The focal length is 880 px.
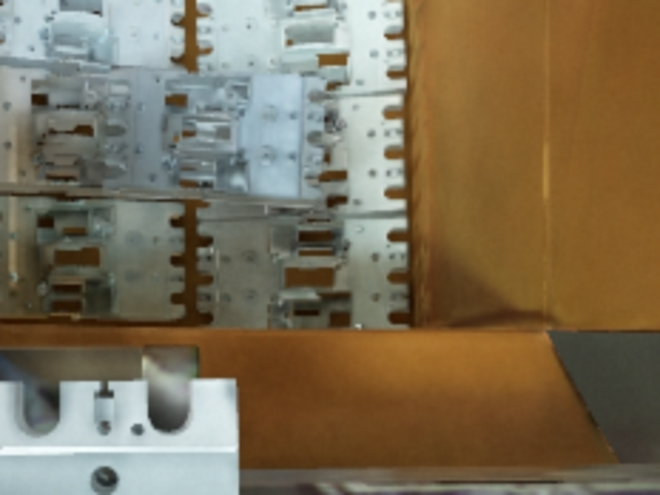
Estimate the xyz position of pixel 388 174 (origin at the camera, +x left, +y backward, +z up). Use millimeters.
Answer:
(-33, -583, 45)

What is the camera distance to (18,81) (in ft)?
1.737

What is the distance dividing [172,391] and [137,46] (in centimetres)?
41.4

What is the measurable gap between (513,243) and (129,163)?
0.714ft

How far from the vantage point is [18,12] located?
0.533 metres

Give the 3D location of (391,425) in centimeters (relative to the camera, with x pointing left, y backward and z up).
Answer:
(-2.2, -36.9, -7.2)

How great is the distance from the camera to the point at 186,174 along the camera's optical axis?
1.757ft

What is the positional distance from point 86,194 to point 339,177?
0.173 m

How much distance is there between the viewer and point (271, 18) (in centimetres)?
58.3

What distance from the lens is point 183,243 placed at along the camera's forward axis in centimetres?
56.7

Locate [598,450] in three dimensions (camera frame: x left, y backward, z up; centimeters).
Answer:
(-10.3, -38.2, -8.2)

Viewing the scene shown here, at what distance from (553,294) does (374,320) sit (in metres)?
0.174

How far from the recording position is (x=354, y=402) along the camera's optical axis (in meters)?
0.370

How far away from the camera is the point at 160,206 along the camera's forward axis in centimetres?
56.3

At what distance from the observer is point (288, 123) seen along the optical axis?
540mm

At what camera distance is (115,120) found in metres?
0.518

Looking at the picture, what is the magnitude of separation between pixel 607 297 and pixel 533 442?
6.6 centimetres

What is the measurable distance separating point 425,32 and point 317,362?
301mm
